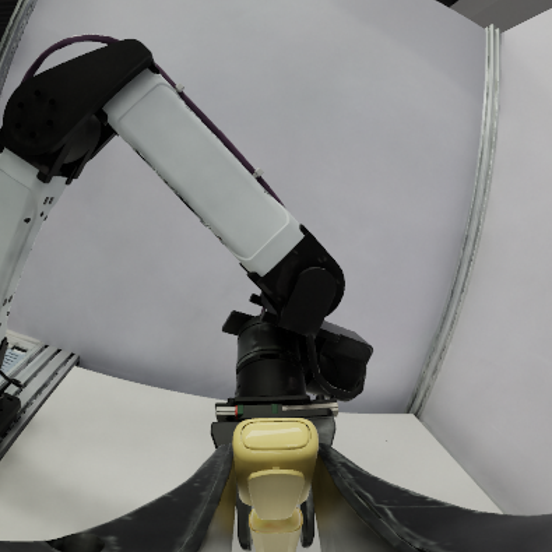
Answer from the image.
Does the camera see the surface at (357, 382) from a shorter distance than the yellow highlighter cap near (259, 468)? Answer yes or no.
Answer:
no
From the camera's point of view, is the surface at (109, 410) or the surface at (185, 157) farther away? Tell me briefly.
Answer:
The surface at (109, 410) is further.
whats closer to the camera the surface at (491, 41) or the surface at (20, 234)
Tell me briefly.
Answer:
The surface at (20, 234) is the nearer one.
